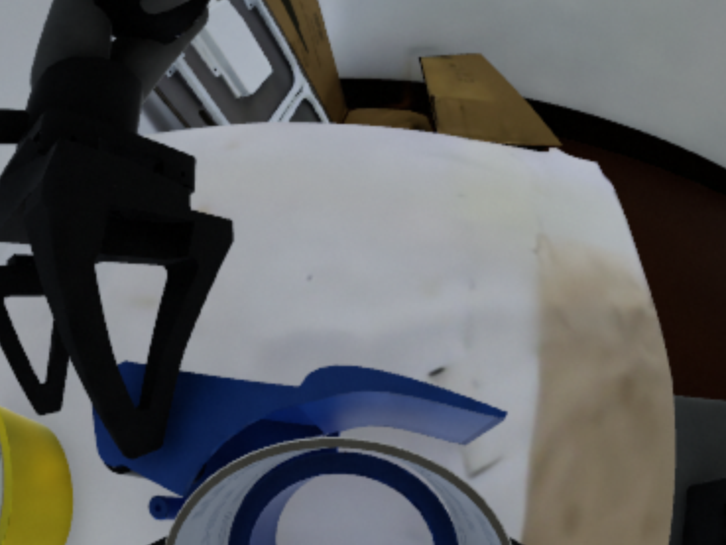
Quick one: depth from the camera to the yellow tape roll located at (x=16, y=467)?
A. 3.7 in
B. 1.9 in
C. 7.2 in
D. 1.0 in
A
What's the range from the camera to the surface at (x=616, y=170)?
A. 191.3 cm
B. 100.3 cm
B
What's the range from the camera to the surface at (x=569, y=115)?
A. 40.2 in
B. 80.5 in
A
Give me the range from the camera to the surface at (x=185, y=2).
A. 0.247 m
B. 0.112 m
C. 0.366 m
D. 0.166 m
B
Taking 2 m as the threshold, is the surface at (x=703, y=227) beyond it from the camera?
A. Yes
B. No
B
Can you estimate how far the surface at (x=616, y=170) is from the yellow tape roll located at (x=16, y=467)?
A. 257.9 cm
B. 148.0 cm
B
